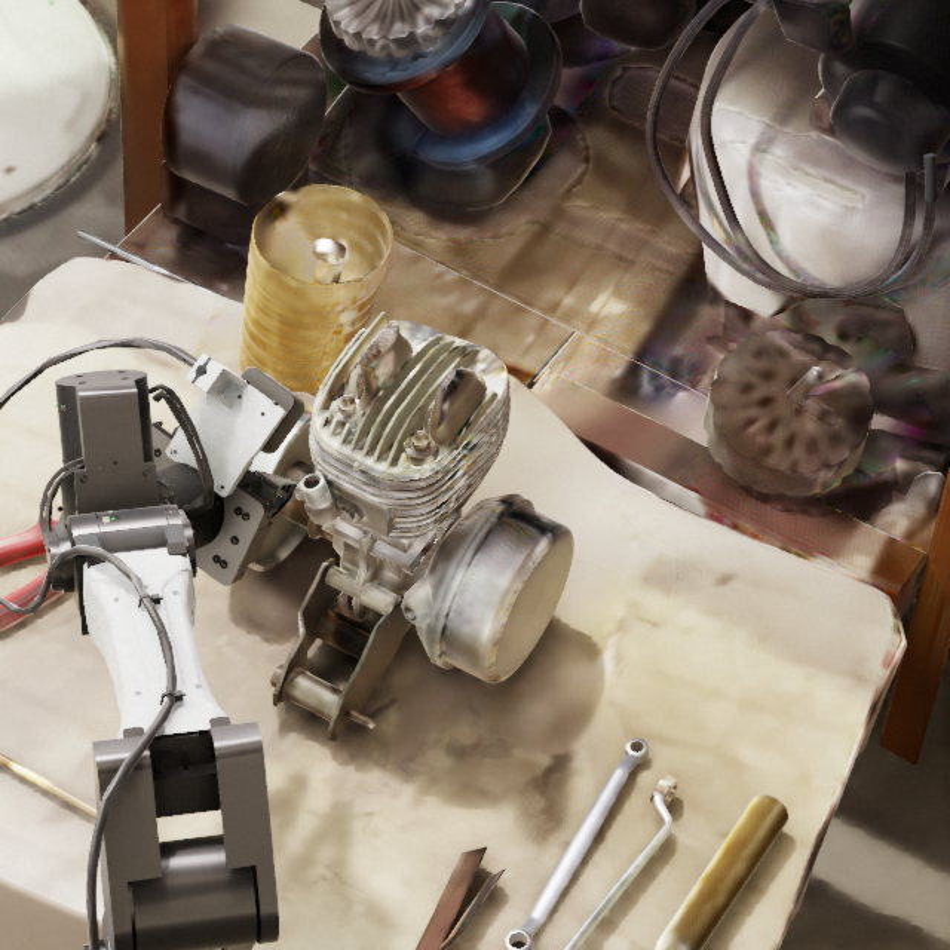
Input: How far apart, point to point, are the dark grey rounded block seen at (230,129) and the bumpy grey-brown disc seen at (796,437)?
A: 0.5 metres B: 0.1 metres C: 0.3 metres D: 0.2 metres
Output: A
